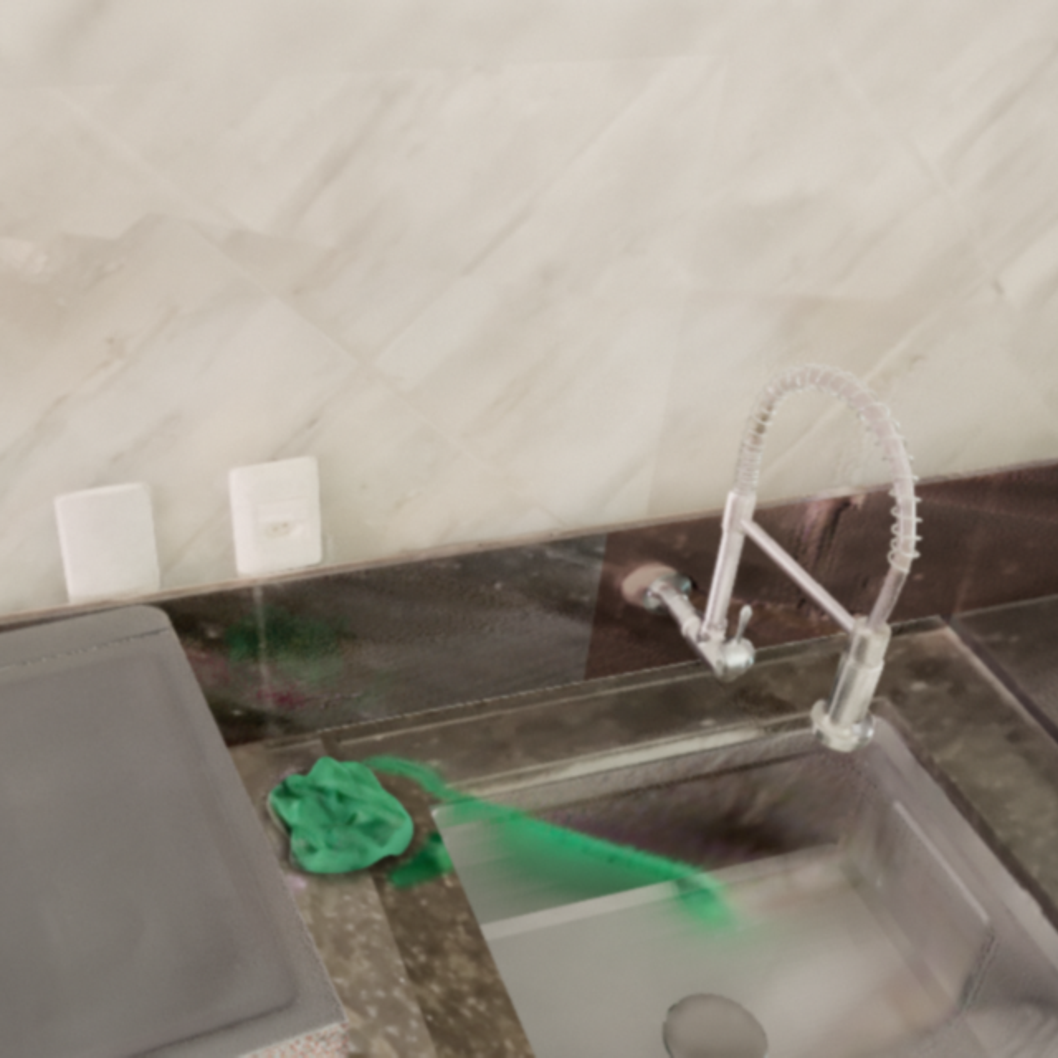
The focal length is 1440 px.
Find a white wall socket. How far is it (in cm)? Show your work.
Position in the image: (288, 523)
Edges: (231, 520), (318, 512)
Size in the image = sqrt((318 - 231)^2 + (520 - 512)^2) = 87 px
Real size ≈ 8.1 cm
Depth = focal length * real size / size in the image = 1440 * 8.1 / 87 = 134.1 cm
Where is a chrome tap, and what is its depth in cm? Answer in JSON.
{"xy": [862, 660], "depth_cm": 117.8}
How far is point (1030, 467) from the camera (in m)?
1.61
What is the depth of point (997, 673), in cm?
164.6
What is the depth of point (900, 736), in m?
1.59
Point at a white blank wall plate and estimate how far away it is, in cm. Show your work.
Position in the image: (104, 531)
Edges: (61, 550), (153, 536)
Size in the image = sqrt((153 - 61)^2 + (550 - 536)^2) = 93 px
Real size ≈ 8.1 cm
Depth = focal length * real size / size in the image = 1440 * 8.1 / 93 = 125.4 cm
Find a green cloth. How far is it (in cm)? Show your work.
Position in the image: (349, 827)
Edges: (287, 838), (387, 793)
Size in the image = sqrt((387 - 287)^2 + (838 - 793)^2) = 110 px
Real size ≈ 10.4 cm
Depth = focal length * real size / size in the image = 1440 * 10.4 / 110 = 136.1 cm
